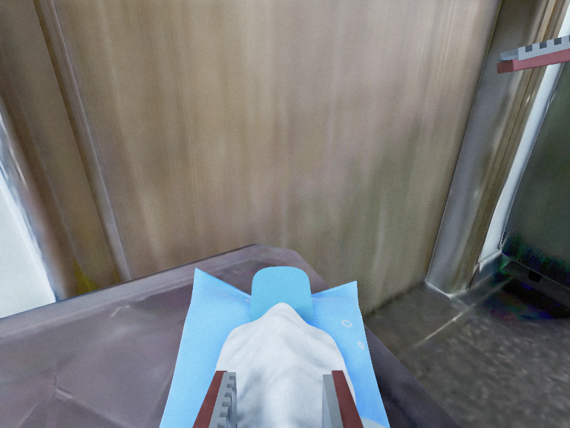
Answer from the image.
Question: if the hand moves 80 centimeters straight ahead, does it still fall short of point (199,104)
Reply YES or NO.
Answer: NO

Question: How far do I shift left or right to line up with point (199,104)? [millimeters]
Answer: The lateral move that lines the hand up with point (199,104) is 107 millimeters left.

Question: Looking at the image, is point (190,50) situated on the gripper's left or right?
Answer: From the hand's current position, point (190,50) is to the left.

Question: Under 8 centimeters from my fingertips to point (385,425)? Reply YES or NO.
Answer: YES

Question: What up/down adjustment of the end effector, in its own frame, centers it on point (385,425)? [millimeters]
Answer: The up/down offset of point (385,425) from the tool axis, in the gripper frame, is 25 millimeters down.

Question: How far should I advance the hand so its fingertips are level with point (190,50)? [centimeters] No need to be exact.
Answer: Looking down the gripper's axis, the fingertips are behind point (190,50) by 34 centimeters.

